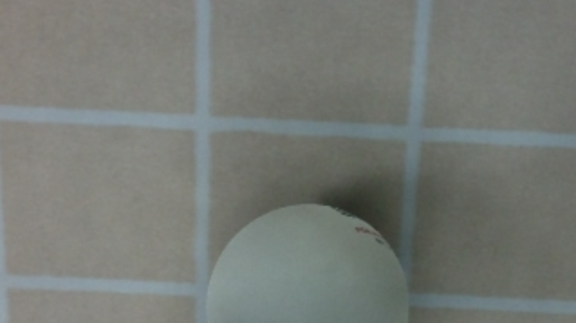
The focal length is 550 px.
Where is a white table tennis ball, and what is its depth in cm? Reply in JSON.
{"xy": [307, 302], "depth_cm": 9.2}
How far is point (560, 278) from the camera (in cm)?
13.1
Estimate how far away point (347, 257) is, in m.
0.10
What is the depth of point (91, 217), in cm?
12.8
